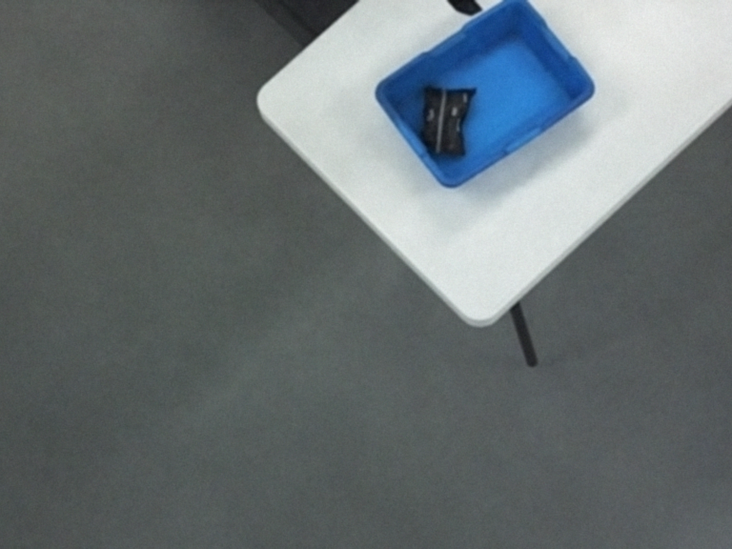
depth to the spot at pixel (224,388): 3.5 meters.
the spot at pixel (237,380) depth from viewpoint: 3.5 meters.
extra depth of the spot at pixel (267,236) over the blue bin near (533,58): 0.8 meters.
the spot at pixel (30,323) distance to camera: 3.6 meters.
